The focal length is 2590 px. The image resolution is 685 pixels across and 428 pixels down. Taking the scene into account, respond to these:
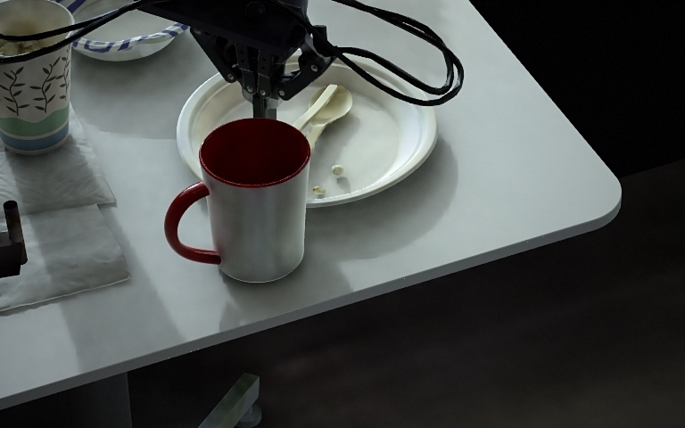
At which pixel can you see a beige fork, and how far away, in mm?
(323, 102), 2258 mm

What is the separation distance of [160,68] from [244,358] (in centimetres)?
84.6

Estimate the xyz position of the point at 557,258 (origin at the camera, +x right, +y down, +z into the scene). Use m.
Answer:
(0.270, 0.055, 3.248)

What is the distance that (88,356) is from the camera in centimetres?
203.6

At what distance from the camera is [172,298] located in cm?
208.7

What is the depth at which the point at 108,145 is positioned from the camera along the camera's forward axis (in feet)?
7.36

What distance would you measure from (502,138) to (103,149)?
345 mm

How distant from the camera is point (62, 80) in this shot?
7.185ft

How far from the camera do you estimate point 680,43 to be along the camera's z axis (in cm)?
326.7

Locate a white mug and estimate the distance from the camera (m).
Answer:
[268, 195], 2.032 m

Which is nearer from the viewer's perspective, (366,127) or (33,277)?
(33,277)

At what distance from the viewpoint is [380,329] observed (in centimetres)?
315.1

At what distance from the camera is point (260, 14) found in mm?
1987

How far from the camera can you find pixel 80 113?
227.8 centimetres

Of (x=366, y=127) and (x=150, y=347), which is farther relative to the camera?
(x=366, y=127)

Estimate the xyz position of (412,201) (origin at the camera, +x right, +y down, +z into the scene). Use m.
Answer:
(0.059, -0.010, 2.176)

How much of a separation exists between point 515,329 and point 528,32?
1.184 feet

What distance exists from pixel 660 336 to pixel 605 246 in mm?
177

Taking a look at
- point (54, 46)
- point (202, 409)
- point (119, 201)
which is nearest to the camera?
point (54, 46)
